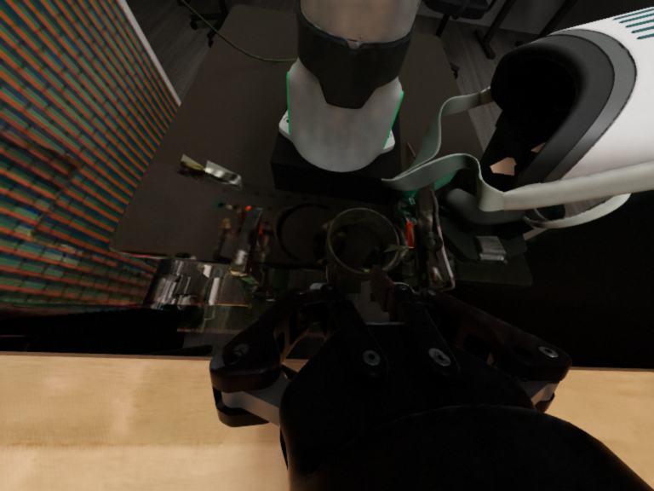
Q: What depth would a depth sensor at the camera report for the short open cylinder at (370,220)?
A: Its depth is about 12.3 inches.
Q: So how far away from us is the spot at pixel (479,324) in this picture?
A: About 3.8 inches.
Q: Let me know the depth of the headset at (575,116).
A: About 6.4 inches from the camera.
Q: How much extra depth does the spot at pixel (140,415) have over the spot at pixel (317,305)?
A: Roughly 2.7 inches.
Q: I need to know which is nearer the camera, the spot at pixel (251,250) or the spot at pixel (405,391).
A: That would be the spot at pixel (405,391).
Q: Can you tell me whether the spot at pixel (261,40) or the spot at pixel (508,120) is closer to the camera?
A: It looks like the spot at pixel (508,120) is nearer.
